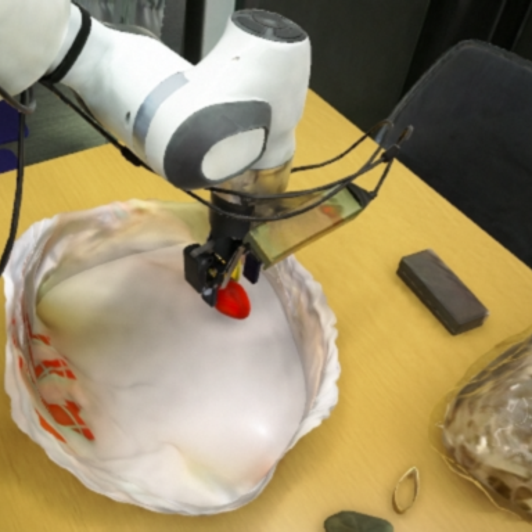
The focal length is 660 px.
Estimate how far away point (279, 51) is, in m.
0.553
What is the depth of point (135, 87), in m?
0.567
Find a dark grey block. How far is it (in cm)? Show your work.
Location: (414, 268)
Edge pixels: (408, 255), (474, 328)
Span in the image = sqrt((474 - 408)^2 + (328 - 255)^2) = 98 px
Physical span ≈ 12.7 cm
Depth = focal length * physical span / span in the image = 660 * 12.7 / 98 = 85.5 cm
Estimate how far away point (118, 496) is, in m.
0.643
